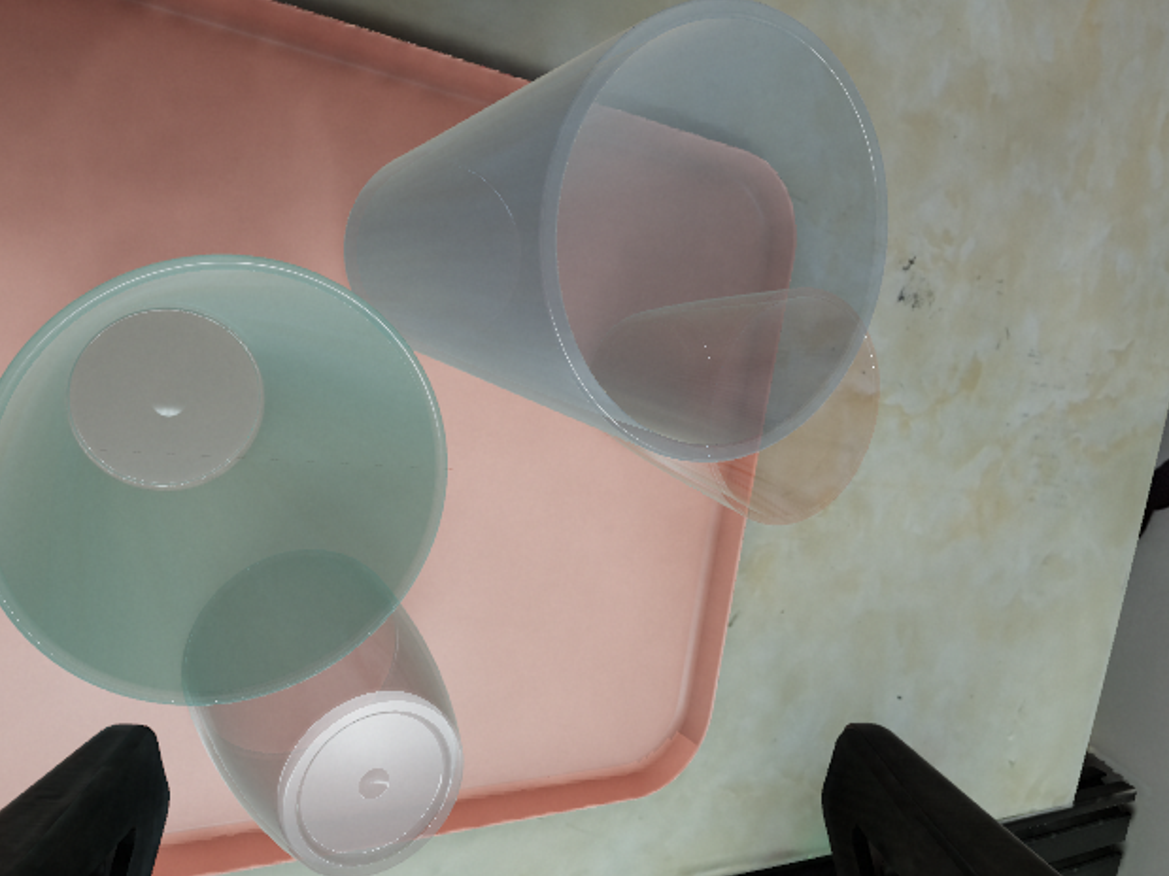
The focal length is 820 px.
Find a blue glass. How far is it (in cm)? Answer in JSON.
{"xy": [618, 291], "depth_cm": 23.7}
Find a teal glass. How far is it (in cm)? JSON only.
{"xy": [210, 465], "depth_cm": 24.4}
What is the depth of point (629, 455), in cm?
32.4
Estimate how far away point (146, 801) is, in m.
0.095
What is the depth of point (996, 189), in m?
0.406
